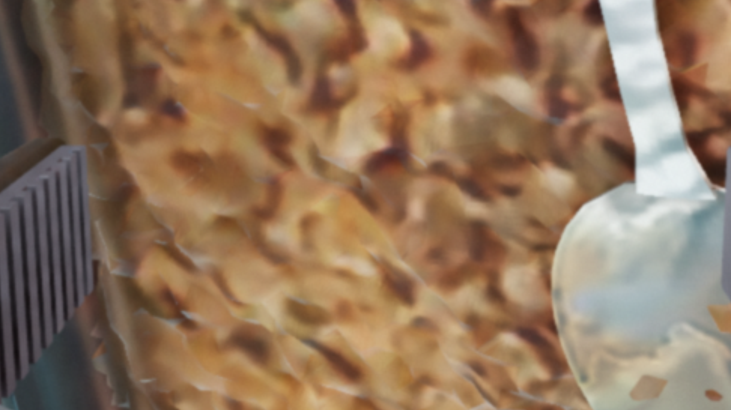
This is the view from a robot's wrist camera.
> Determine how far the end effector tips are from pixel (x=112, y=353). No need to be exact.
~0.29 m
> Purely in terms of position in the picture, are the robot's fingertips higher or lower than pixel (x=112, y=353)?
higher
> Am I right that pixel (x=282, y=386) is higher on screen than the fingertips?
no
